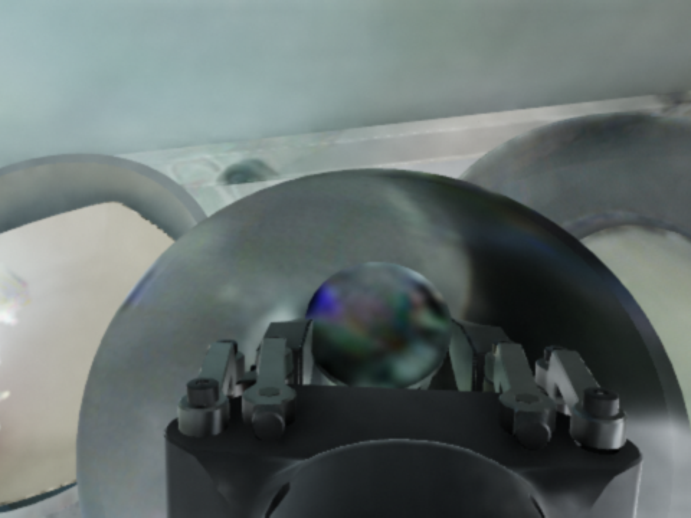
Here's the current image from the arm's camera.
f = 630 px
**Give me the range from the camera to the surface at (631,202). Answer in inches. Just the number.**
21.4

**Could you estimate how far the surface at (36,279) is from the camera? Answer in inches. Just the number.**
18.1

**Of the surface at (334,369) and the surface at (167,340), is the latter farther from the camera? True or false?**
true

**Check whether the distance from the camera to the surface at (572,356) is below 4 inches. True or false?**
false

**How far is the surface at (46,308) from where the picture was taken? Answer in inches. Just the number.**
17.6

